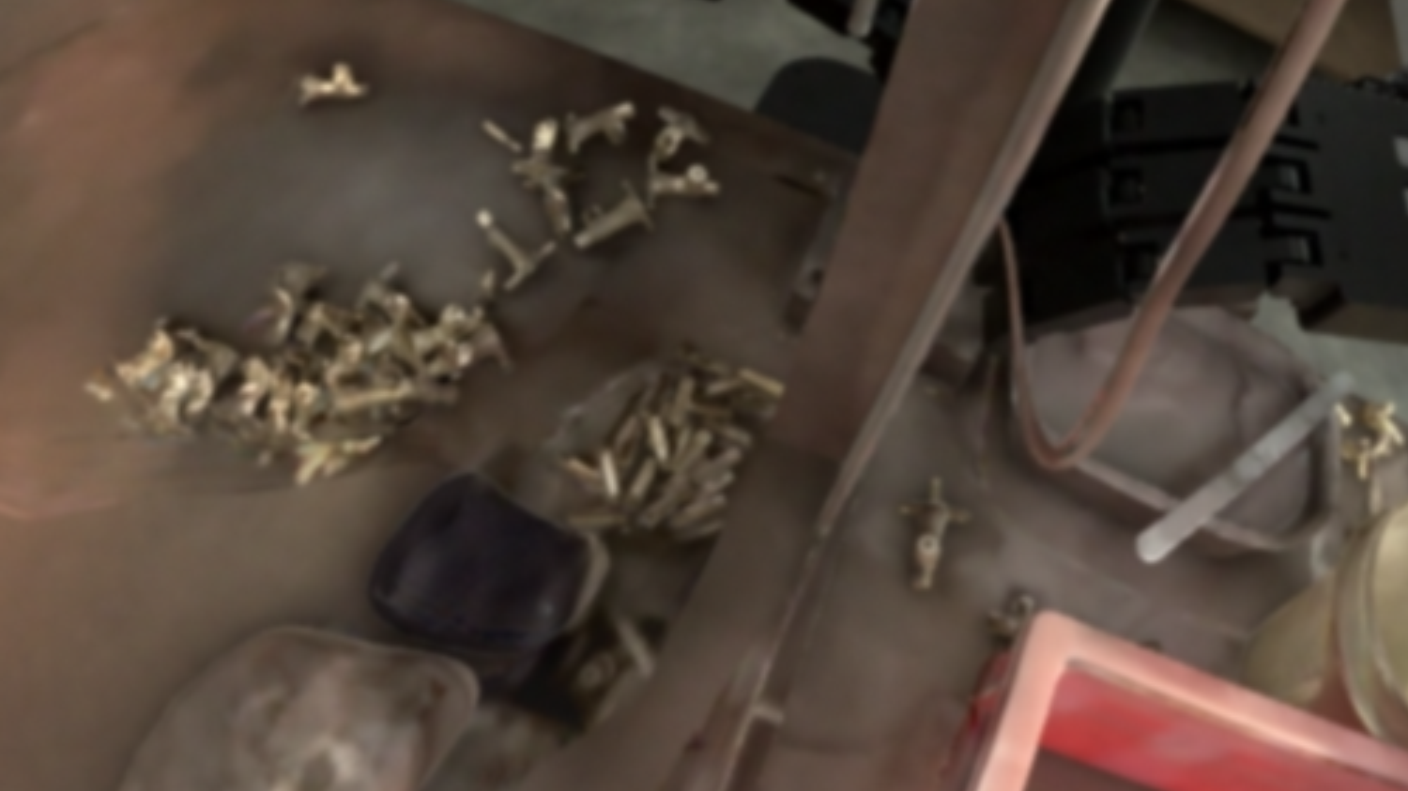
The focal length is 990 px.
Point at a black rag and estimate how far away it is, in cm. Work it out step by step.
Location: (536, 575)
Opposite edges: (397, 529), (568, 623)
Apparent size = √((568 − 397)² + (623 − 529)²) = 195 px
Real size ≈ 8.6 cm
Distance from the camera = focal length × real size / apparent size = 990 × 8.6 / 195 = 43.7 cm
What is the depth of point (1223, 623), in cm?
45.7
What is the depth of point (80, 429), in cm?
44.9
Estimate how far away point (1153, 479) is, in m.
0.460
